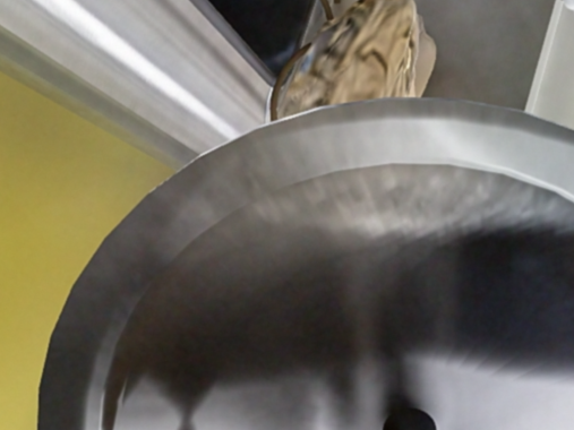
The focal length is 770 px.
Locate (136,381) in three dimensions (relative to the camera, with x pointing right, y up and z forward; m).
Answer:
(-0.015, -0.017, 0.080)

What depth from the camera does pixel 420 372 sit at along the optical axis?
0.268ft

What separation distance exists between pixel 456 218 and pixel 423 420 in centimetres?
2.3

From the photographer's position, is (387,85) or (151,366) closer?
(151,366)

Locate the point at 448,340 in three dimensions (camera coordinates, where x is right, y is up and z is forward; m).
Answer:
(0.017, -0.013, 0.080)

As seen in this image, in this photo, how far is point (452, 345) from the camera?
0.08m

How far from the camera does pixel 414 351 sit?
0.08m

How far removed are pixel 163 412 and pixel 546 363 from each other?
0.04 m

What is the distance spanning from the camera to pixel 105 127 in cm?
28.4

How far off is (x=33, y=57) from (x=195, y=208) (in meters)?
0.17

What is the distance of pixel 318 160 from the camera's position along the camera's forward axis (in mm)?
69

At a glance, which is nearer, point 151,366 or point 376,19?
point 151,366

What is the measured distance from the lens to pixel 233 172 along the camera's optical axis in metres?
0.07

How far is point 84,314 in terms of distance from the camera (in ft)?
0.25

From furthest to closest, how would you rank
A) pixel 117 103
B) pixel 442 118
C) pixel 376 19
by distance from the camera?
1. pixel 376 19
2. pixel 117 103
3. pixel 442 118

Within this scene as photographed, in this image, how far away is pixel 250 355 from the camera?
0.08 metres

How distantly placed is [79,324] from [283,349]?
0.068 feet
